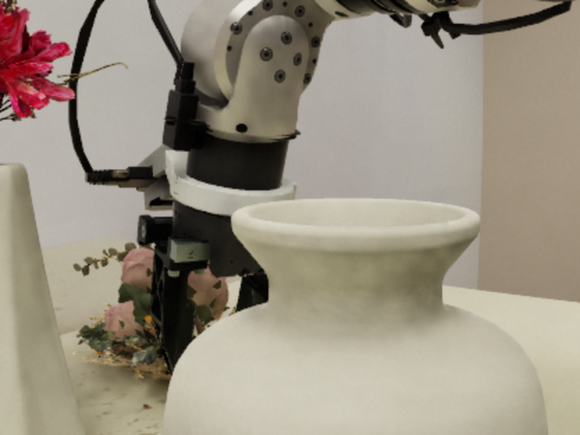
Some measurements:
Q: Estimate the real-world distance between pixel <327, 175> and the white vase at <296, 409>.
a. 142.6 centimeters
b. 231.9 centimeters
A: a
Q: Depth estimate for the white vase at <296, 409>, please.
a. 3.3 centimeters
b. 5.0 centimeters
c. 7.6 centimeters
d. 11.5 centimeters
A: c
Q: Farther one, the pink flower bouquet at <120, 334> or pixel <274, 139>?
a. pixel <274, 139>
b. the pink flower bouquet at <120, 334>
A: b
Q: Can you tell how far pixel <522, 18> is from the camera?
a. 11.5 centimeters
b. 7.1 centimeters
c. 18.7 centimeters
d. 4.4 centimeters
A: c
